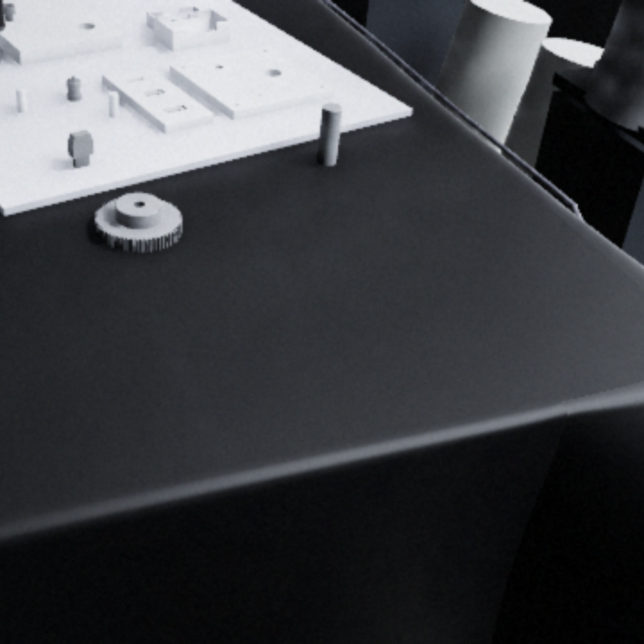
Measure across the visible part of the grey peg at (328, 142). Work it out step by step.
True span ≈ 5.1 cm
Opposite edges: (326, 166), (332, 103)
Span in pixels = √((332 − 326)² + (166 − 103)²) = 63 px
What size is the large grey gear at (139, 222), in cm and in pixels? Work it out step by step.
True span ≈ 6.1 cm
Opposite edges: (95, 222), (182, 222)
Span in pixels = 182 − 95 = 87 px
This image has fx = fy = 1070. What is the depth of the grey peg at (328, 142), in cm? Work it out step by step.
Distance = focal length × true span / span in pixels = 1070 × 5.1 / 63 = 86.6 cm
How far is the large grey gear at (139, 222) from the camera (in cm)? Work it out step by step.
Distance = focal length × true span / span in pixels = 1070 × 6.1 / 87 = 75.0 cm
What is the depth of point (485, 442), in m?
0.620
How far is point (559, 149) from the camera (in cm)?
103.5
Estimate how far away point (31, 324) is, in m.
0.666
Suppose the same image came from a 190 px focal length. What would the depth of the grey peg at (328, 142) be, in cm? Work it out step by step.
Distance = focal length × true span / span in pixels = 190 × 5.1 / 63 = 15.4 cm
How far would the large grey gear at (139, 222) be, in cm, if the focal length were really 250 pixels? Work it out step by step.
Distance = focal length × true span / span in pixels = 250 × 6.1 / 87 = 17.5 cm
